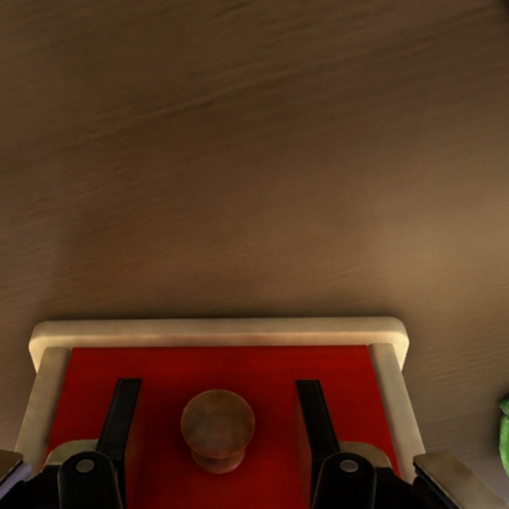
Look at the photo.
Fingertips to the spot at (x=151, y=83): how far in centimetres?
Answer:
About 9.6 centimeters
Could you work out how far sideways the hand has to go to line up with the spot at (x=245, y=113) in centimetres?
Answer:
Right: 0.8 centimeters
Robot, how far forward along the tool axis is the spot at (x=245, y=113) from your fingertips in centimetres?
Answer:
About 2.4 centimeters
On the wrist camera, does the arm need to shift up or down to be pointed dead at the spot at (x=245, y=113)?
Answer:
Up
